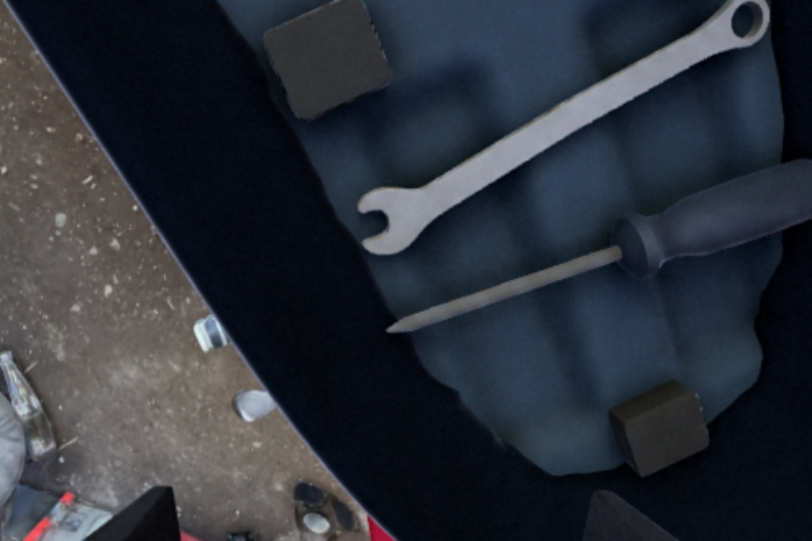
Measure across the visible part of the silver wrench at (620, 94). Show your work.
Real span ≈ 13.7 cm
Edge pixels: (387, 219), (769, 15)
Span in the image = √((769 - 387)² + (219 - 15)²) = 433 px
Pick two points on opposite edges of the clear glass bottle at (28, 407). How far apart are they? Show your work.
Real span ≈ 23.4 cm
Edge pixels: (8, 350), (46, 457)
Span in the image = √((46 - 8)² + (457 - 350)²) = 114 px
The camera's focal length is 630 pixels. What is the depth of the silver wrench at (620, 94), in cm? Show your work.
Depth = focal length × real span / span in the image = 630 × 13.7 / 433 = 19.9 cm
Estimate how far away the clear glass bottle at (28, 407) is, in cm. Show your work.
Depth = focal length × real span / span in the image = 630 × 23.4 / 114 = 129.3 cm
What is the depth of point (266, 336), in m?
0.17
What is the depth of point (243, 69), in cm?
17.8
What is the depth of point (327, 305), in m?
0.19
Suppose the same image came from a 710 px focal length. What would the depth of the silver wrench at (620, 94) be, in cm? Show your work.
Depth = focal length × real span / span in the image = 710 × 13.7 / 433 = 22.5 cm
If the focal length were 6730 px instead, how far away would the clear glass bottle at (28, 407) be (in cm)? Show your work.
Depth = focal length × real span / span in the image = 6730 × 23.4 / 114 = 1381.4 cm
